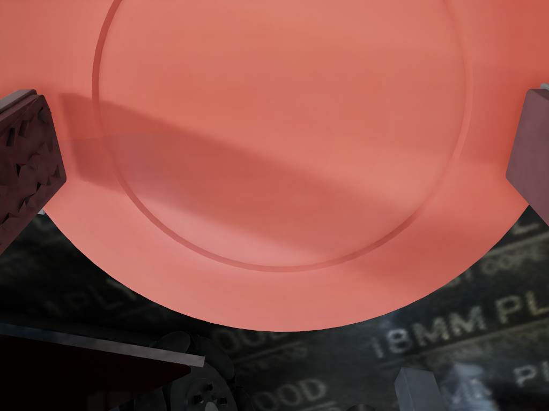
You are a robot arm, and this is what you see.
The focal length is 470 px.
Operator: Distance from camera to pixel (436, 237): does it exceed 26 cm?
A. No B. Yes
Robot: A. No
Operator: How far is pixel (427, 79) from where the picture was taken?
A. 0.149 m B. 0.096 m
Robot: B. 0.096 m
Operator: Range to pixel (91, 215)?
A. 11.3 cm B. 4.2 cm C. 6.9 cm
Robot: A. 11.3 cm
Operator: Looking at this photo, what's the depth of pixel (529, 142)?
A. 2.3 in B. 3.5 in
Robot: B. 3.5 in
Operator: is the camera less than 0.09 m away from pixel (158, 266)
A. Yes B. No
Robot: B. No
